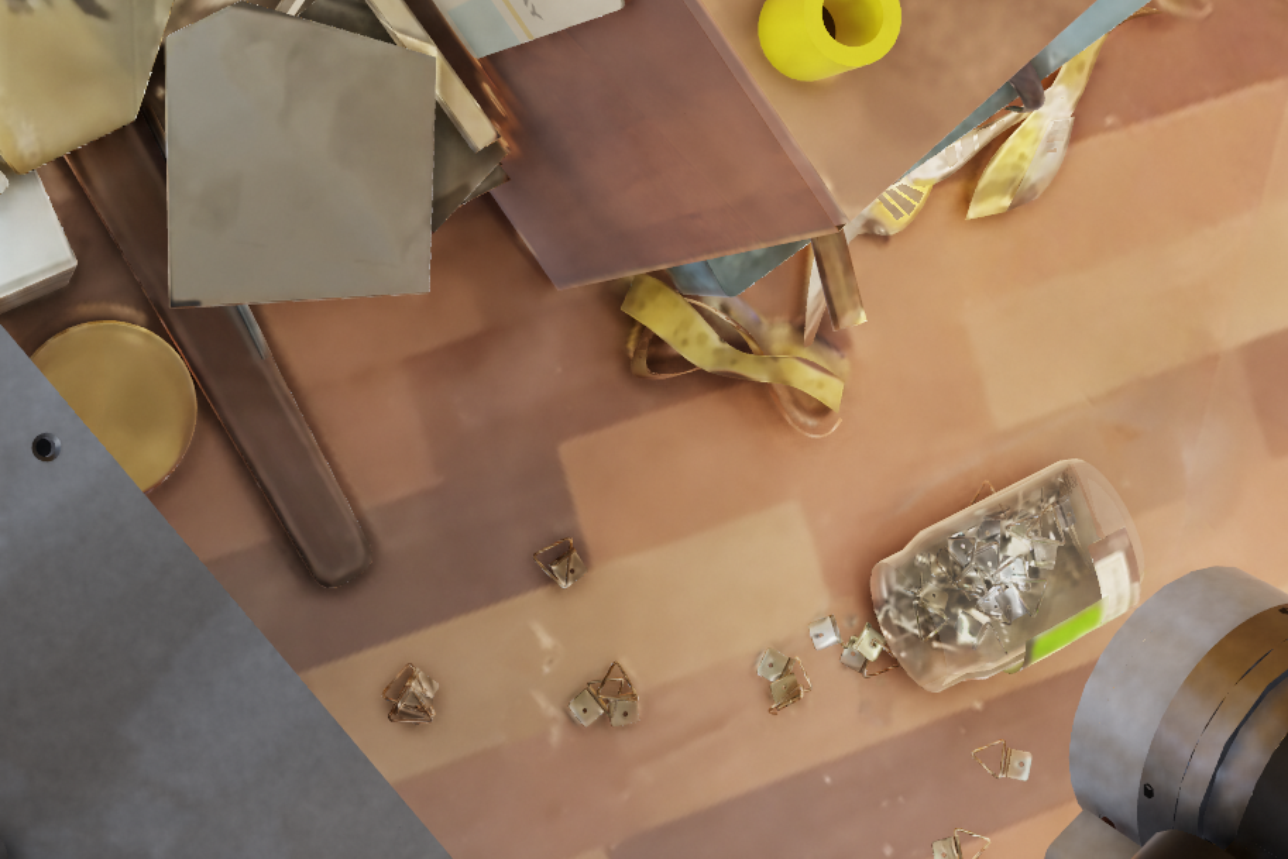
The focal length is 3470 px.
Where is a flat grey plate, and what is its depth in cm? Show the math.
Position in the image: (248, 195)
Edges: (300, 17), (300, 301)
Size in the image = 301 - 17 = 284 px
Actual size: about 12.0 cm
Distance = focal length * actual size / size in the image = 3470 * 12.0 / 284 = 146.6 cm
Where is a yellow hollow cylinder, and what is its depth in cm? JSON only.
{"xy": [872, 4], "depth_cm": 126.2}
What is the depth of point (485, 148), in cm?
151.7
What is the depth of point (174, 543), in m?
1.191
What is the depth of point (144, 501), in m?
1.188
